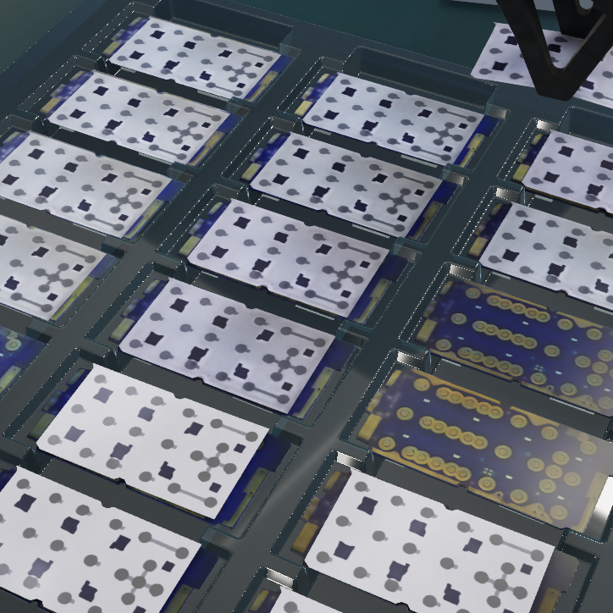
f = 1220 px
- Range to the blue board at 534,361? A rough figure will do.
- 48 cm
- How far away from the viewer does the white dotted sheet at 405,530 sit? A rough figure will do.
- 43 cm
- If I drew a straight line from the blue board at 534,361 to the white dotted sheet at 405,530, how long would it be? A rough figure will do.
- 10 cm
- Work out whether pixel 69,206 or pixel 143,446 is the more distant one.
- Pixel 69,206
